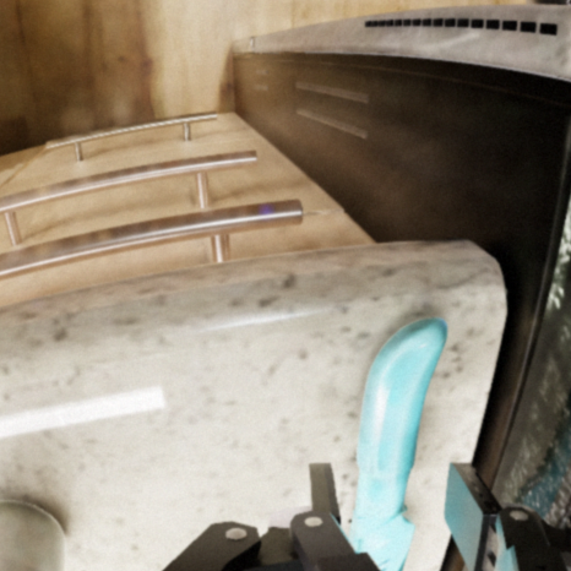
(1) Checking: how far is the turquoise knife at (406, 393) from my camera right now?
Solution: 159 mm
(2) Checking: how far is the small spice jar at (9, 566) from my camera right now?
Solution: 130 mm
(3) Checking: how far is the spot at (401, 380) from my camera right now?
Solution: 157 mm
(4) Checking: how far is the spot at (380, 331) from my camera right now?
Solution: 163 mm
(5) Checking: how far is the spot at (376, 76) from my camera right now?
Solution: 270 mm
